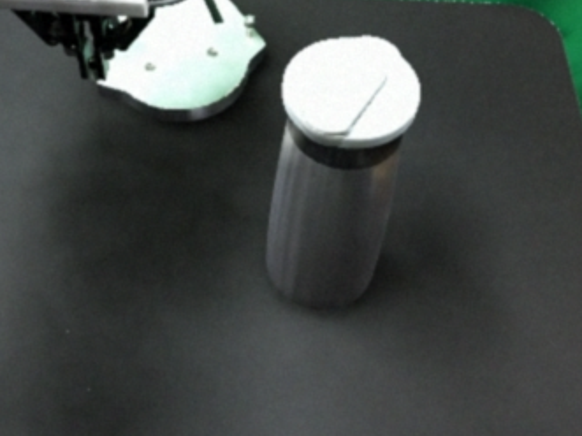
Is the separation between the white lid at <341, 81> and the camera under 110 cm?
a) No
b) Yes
b)
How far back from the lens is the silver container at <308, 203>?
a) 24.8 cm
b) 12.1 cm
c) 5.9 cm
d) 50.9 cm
d)
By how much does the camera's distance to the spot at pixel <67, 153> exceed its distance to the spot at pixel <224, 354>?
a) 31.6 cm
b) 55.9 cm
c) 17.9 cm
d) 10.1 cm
d)
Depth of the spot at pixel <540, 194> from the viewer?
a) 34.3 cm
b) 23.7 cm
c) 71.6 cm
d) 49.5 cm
c)
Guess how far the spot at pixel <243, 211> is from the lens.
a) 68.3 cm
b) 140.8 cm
a)
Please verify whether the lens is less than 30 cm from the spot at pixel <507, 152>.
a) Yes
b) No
b)
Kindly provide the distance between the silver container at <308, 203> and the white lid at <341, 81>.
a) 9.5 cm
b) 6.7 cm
a)
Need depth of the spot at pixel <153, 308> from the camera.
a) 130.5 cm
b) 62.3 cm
b)
